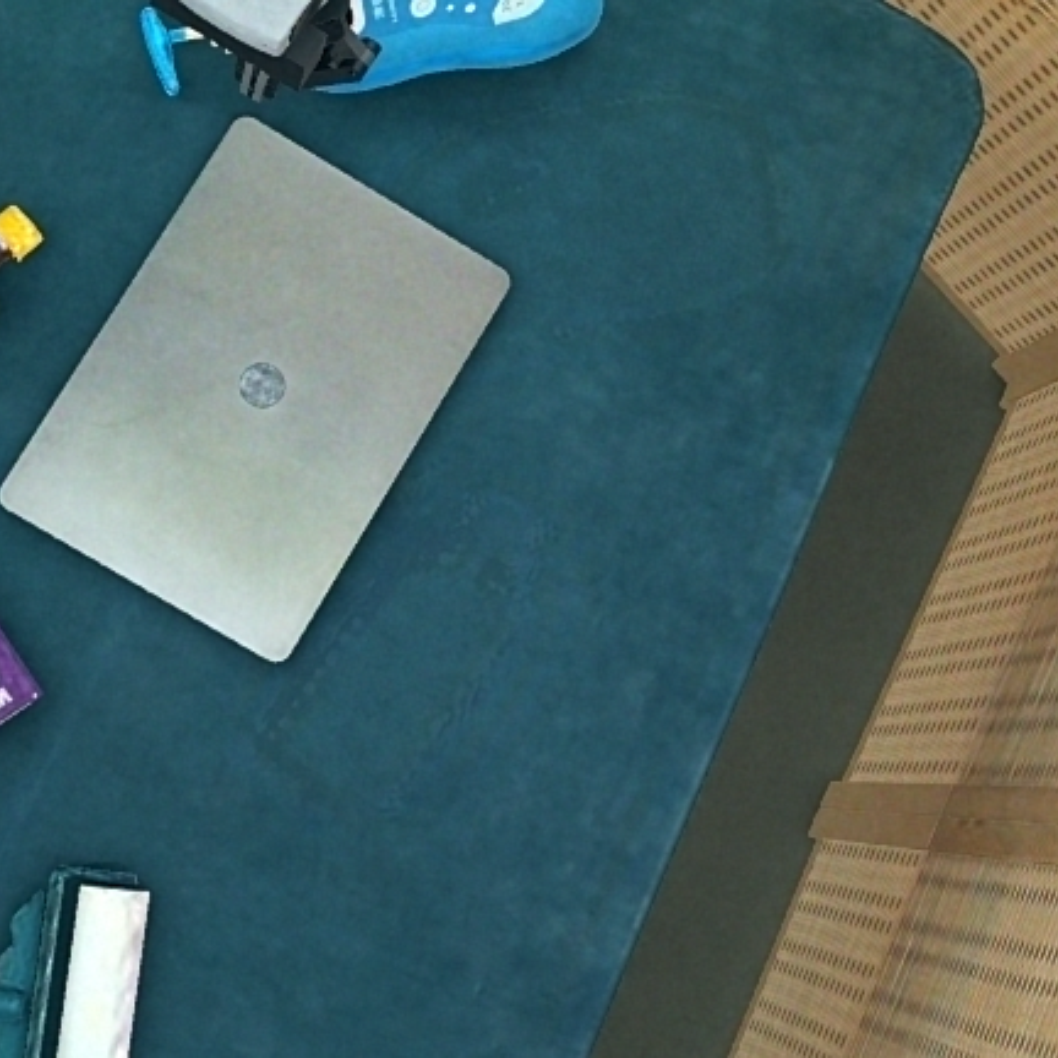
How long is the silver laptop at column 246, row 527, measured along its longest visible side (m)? 0.30
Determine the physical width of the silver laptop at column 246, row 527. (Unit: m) 0.21
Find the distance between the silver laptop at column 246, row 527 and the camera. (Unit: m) 1.41
